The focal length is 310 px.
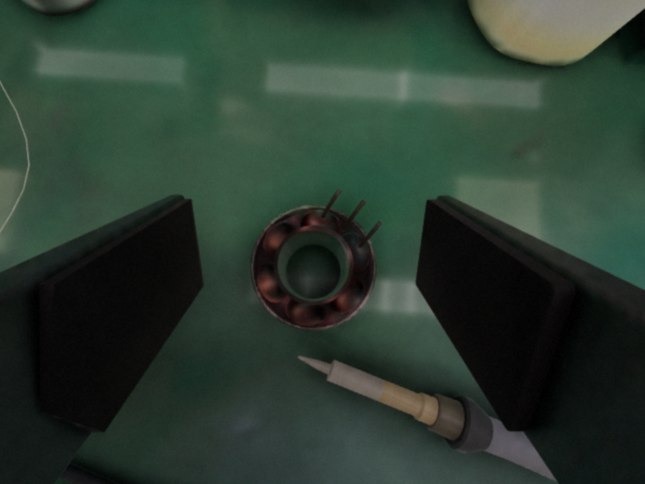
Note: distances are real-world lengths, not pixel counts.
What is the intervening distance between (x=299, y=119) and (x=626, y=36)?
0.582ft

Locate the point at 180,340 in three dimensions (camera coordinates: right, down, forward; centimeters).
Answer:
(-6.3, 4.3, 13.6)

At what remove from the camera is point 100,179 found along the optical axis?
0.15 m

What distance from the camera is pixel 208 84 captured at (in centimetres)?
15.6

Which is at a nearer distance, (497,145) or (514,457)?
(514,457)

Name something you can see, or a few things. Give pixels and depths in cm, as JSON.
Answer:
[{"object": "motor stator", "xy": [321, 228], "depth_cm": 10.7}]

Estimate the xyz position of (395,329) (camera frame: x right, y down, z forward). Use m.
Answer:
(0.033, 0.039, 0.140)

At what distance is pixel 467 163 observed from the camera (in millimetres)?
154

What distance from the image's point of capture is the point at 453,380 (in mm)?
137

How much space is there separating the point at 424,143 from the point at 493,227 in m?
0.10

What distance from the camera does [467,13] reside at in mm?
168

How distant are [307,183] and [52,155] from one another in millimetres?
124

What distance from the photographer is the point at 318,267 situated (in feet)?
0.47

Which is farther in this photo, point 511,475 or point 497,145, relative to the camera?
point 497,145

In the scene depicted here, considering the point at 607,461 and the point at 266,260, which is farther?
the point at 266,260

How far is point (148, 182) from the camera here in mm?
147

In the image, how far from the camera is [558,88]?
0.531 ft

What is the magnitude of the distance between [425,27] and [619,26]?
8.5 cm
